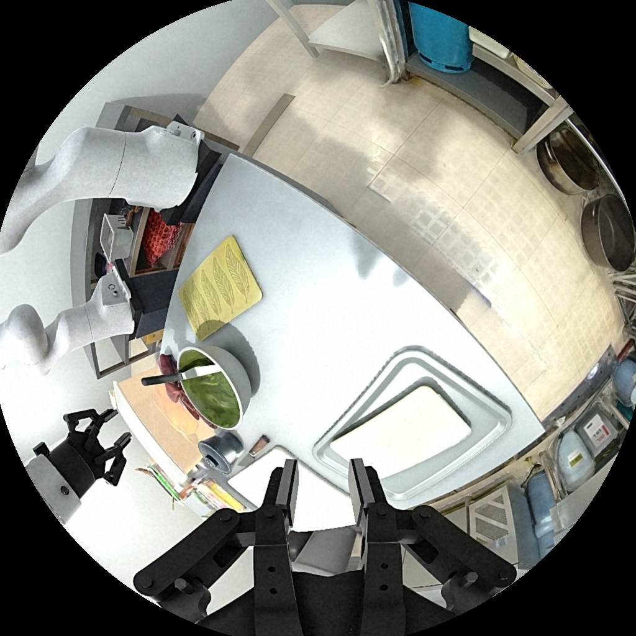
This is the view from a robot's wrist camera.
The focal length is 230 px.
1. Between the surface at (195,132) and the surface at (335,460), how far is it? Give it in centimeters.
They're about 65.7 centimetres apart.
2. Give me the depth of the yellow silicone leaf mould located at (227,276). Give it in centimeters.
That's 34.2 centimetres.
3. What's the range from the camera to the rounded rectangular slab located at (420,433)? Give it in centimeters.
I'd say 27.5 centimetres.
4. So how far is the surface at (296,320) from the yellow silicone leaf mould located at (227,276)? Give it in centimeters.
I get 13.8 centimetres.
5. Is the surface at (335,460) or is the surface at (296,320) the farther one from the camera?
The surface at (335,460) is deeper.
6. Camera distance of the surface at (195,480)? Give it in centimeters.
It's roughly 53.5 centimetres from the lens.
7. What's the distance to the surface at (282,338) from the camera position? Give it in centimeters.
33.5 centimetres.
